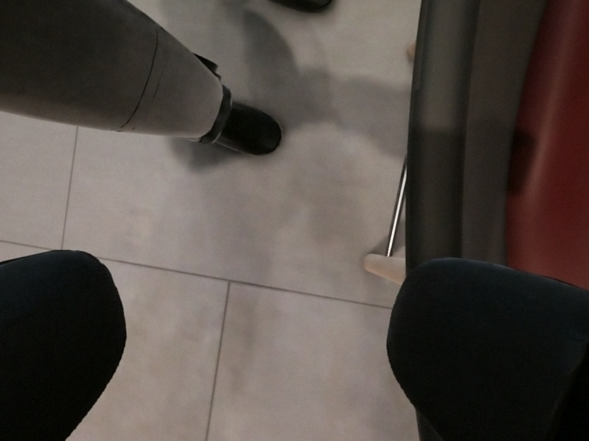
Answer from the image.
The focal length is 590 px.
- Say the depth of point 242,205. Give it in inches. A rough figure will do. Just the number.
= 38
- What distance is point 268,98 from the camera at (inches)? A rough figure will do. Just the number.
= 37
- If I drew a straight line from point 588,64 to point 186,321, how long would it be (inches)? A rough figure will do. Just the number.
= 32
- Tell me the distance between the camera and point 186,321. Give it in inches. A rough figure will do. Just the number.
= 38
